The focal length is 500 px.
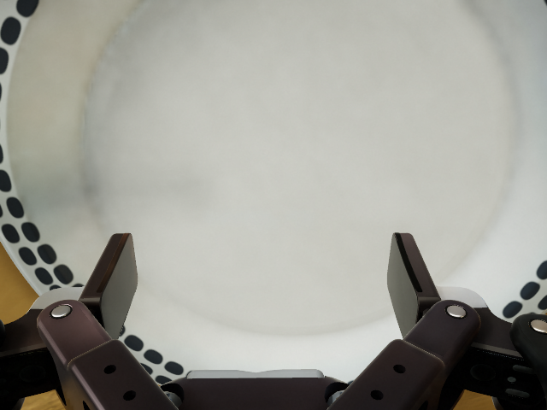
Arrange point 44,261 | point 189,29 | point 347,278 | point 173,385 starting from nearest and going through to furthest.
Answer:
point 173,385 < point 189,29 < point 44,261 < point 347,278

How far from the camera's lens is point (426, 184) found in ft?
0.712

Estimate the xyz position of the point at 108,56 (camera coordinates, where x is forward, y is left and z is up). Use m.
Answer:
(0.190, 0.063, 0.057)

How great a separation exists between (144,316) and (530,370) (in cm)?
17.7

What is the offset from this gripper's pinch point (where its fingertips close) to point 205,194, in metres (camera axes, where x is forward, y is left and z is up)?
(0.037, 0.026, 0.015)

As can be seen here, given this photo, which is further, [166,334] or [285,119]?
[166,334]

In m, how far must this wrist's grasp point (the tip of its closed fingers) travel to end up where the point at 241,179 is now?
0.041

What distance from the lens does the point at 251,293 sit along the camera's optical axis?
24.5 centimetres

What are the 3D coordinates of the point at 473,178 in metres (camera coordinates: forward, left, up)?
(0.215, -0.087, 0.012)

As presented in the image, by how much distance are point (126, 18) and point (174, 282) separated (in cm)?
12.2

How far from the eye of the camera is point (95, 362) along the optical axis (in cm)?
10.4

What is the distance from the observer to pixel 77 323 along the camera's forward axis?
0.395ft

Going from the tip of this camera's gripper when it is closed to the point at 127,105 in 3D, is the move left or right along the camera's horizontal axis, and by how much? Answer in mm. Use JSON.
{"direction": "left", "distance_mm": 54}

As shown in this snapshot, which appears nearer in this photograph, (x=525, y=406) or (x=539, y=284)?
(x=525, y=406)

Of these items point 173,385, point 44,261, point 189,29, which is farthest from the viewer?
point 44,261

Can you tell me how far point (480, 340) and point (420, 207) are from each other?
0.106 meters

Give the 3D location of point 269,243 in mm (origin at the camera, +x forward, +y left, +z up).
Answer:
(231, 2, -18)

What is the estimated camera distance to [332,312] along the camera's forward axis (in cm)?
25.1

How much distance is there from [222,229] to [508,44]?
0.454ft

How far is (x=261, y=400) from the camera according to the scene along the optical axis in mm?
103

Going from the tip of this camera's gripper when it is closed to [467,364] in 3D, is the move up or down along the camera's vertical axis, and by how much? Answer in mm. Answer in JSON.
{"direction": "down", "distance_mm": 29}

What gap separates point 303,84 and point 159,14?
60 mm

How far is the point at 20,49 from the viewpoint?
6.81 inches

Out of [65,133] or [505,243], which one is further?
[505,243]

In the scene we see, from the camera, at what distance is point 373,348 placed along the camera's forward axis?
0.254 meters

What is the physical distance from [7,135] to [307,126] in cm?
11.6

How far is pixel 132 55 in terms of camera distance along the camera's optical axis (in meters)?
0.190
